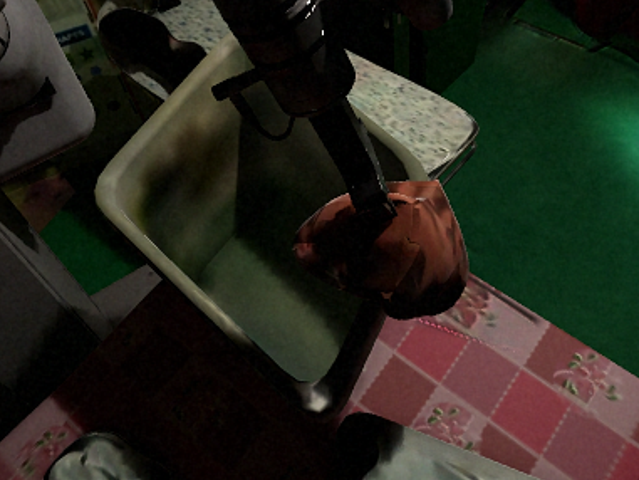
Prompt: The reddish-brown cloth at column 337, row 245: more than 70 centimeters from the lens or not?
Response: No

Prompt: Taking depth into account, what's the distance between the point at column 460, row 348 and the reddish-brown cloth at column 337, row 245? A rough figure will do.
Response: Around 37 centimeters

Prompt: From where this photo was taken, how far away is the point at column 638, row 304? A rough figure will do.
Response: Around 164 centimeters

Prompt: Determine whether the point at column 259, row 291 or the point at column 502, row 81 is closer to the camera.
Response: The point at column 259, row 291

